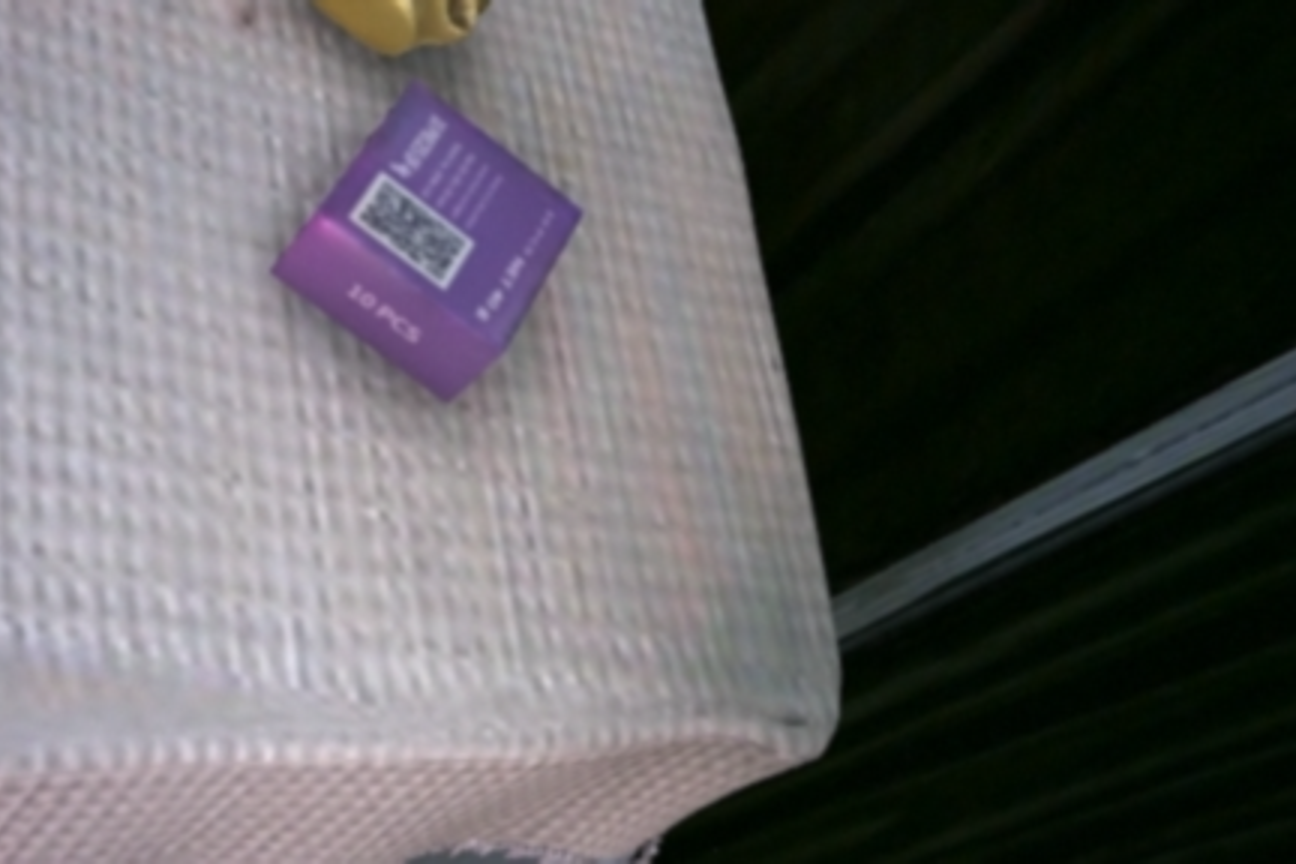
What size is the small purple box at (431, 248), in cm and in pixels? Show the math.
Actual span ~ 7.4 cm
Edges: (363, 341), (505, 150)
Span in the image = sqrt((505 - 363)**2 + (341 - 150)**2) = 238 px
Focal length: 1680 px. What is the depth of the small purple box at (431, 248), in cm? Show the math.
Distance = focal length * actual span / span in the image = 1680 * 7.4 / 238 = 52.2 cm
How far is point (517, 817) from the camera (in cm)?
55.9
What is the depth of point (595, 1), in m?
0.621
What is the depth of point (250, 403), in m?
0.473
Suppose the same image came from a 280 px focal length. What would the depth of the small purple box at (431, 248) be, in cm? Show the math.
Distance = focal length * actual span / span in the image = 280 * 7.4 / 238 = 8.7 cm
